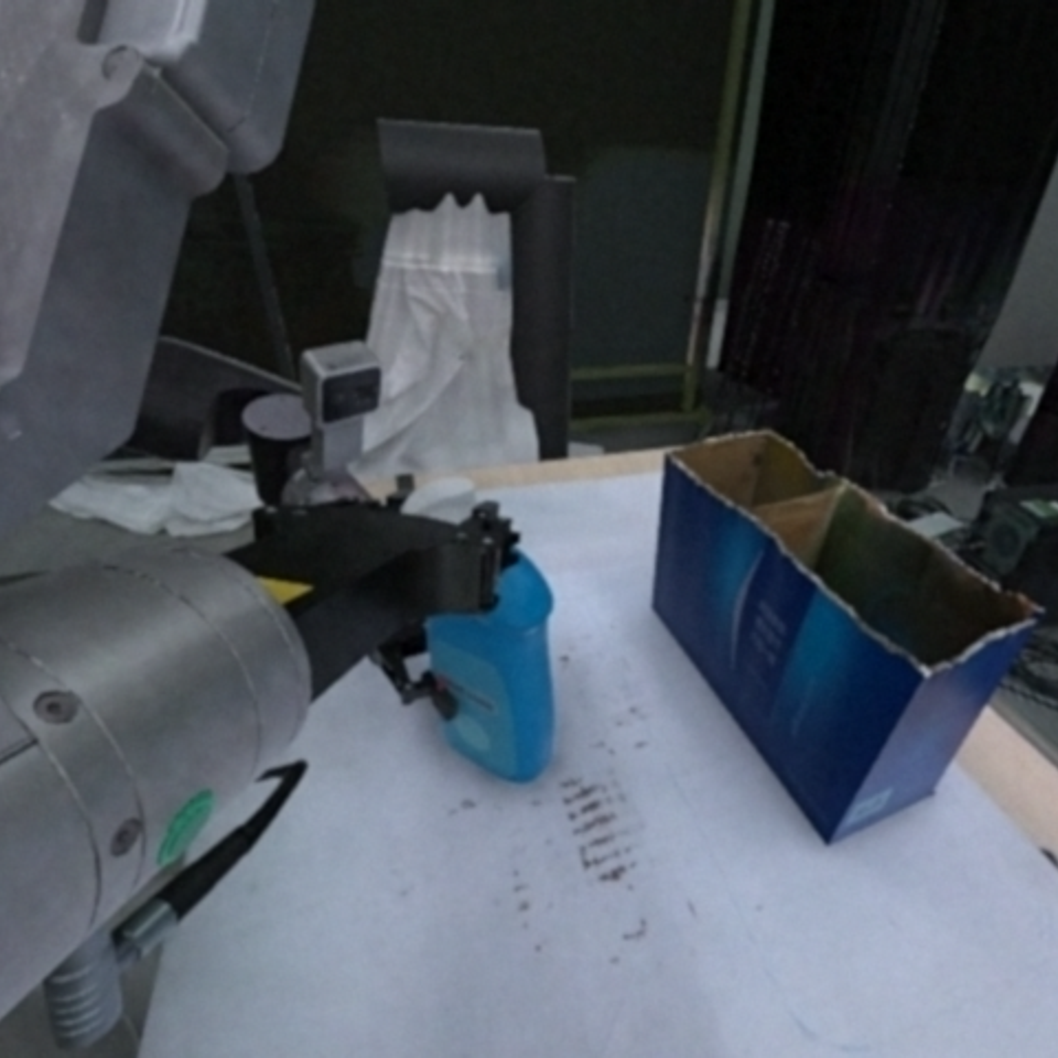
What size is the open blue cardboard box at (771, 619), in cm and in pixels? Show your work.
Real size ≈ 25.4 cm
Edges: (656, 543), (962, 744)
Size in pixels = √((962 - 656)² + (744 - 543)²) = 366 px
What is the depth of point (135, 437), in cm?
44.2
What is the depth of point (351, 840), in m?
0.365
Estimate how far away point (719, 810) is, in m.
0.395
